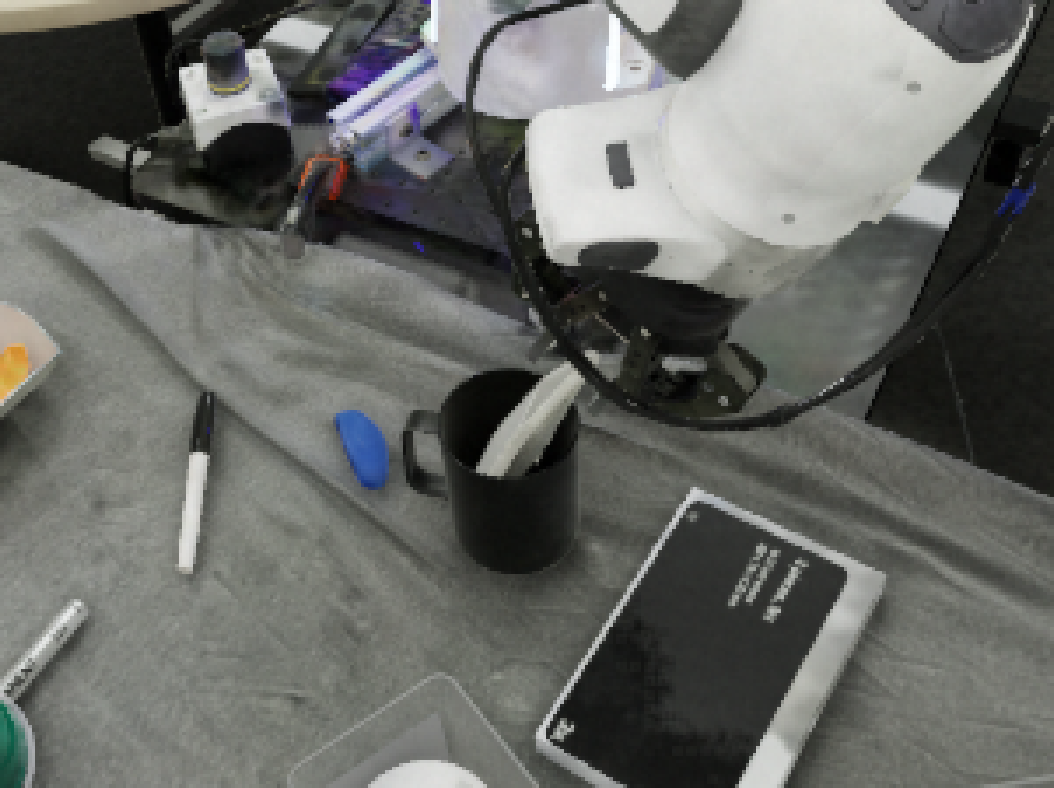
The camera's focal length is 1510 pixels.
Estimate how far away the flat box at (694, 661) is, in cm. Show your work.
Physical size ≈ 12.2 cm
Edges: (609, 617), (815, 723)
Apparent size = √((815 - 609)² + (723 - 617)²) = 232 px
Distance = focal length × physical size / apparent size = 1510 × 12.2 / 232 = 79.4 cm
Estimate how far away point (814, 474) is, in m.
0.95
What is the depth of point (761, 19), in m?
0.53
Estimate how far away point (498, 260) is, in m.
1.11
